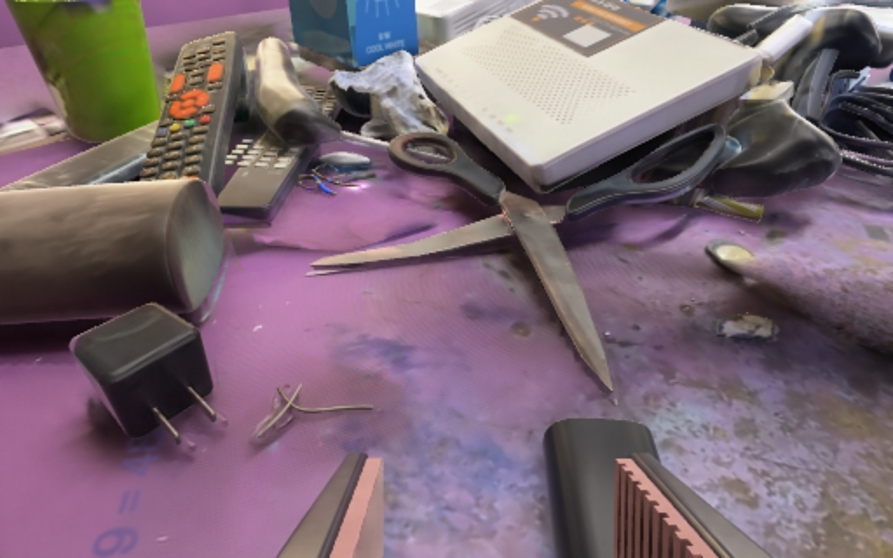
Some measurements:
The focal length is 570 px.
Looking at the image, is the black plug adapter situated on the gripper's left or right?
left

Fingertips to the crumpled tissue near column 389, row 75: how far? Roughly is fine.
33 cm

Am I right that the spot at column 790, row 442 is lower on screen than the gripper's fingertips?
no

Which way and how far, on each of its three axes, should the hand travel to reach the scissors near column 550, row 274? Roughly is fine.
4 cm to the right, 4 cm up, 15 cm forward

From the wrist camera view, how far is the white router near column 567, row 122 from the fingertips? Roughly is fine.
23 cm

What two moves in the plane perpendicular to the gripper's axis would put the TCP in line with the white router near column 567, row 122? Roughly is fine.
5 cm to the right, 12 cm up

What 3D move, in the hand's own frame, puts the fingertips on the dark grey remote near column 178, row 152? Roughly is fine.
16 cm to the left, 10 cm up, 22 cm forward

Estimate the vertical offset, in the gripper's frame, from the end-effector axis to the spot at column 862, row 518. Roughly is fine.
3 cm down

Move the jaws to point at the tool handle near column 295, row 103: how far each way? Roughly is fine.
10 cm to the left, 14 cm up

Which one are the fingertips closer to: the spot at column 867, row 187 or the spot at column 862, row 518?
the spot at column 862, row 518

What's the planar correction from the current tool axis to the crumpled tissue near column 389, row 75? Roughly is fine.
5 cm to the left, 17 cm up

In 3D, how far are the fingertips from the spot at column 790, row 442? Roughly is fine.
14 cm

